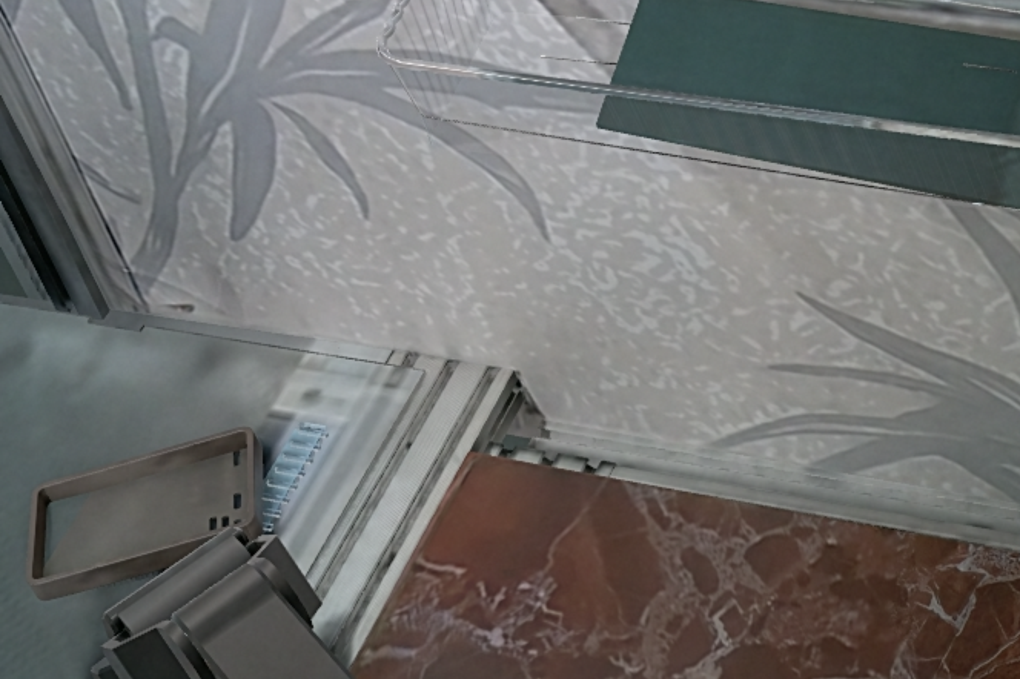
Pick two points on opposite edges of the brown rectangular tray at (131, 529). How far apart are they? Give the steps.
Physical size ≈ 15.4 cm
Opposite edges: (27, 547), (262, 480)
Size in pixels = √((262 − 27)² + (547 − 480)²) = 244 px
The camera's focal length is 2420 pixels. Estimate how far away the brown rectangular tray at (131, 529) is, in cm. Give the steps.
Depth = focal length × physical size ÷ size in pixels = 2420 × 15.4 ÷ 244 = 152.7 cm
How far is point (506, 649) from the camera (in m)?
1.394
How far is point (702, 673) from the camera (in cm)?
135.1
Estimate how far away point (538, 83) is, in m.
1.154
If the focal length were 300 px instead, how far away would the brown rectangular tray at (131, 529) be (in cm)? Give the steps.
Depth = focal length × physical size ÷ size in pixels = 300 × 15.4 ÷ 244 = 18.9 cm
